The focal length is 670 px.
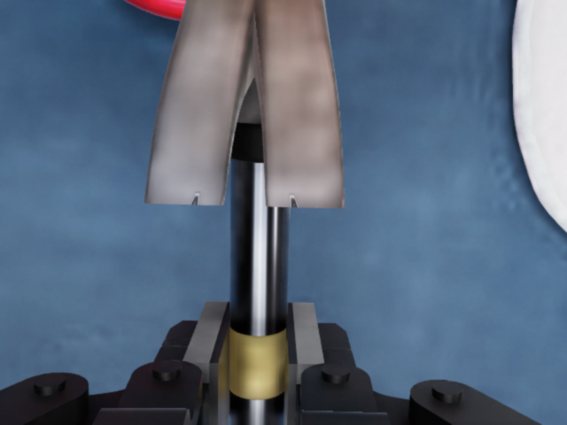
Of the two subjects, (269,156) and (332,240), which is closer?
(269,156)

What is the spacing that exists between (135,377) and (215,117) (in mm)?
51

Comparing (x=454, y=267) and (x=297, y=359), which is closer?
(x=297, y=359)

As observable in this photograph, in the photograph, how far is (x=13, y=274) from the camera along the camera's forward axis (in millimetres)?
229

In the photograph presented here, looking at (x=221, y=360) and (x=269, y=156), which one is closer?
(x=269, y=156)

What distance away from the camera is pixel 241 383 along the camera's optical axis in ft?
0.47

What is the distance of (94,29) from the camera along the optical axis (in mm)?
221

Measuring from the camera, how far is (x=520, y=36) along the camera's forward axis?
0.21m

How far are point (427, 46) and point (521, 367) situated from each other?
11.5cm

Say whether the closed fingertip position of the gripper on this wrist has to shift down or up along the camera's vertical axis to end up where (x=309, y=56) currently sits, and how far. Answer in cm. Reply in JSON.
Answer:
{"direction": "up", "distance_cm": 5.4}

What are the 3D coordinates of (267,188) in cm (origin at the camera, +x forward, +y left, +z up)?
(8.6, 0.2, 0.3)

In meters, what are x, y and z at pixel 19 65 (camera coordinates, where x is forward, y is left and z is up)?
(0.222, 0.087, 0.048)

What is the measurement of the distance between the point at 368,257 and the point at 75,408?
0.448 ft

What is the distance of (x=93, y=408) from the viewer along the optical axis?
0.373 ft

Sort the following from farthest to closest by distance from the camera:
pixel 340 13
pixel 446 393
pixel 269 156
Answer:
pixel 340 13, pixel 446 393, pixel 269 156

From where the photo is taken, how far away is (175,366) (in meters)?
0.12

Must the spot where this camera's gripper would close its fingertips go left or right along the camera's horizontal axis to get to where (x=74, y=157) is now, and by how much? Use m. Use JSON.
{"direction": "left", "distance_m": 0.064}

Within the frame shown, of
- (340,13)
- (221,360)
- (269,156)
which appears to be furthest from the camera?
(340,13)

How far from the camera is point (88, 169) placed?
0.740 ft

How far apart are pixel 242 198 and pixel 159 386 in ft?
0.13

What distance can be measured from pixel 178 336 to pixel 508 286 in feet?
0.43

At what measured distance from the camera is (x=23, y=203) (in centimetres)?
22.7

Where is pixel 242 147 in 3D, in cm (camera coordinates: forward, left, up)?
(13.0, 0.8, 1.3)

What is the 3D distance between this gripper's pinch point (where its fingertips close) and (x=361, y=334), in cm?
8.3

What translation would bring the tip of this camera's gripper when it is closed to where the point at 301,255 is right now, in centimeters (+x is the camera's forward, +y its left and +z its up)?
(7.3, -1.2, 1.8)

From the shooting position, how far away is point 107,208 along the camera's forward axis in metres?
0.23
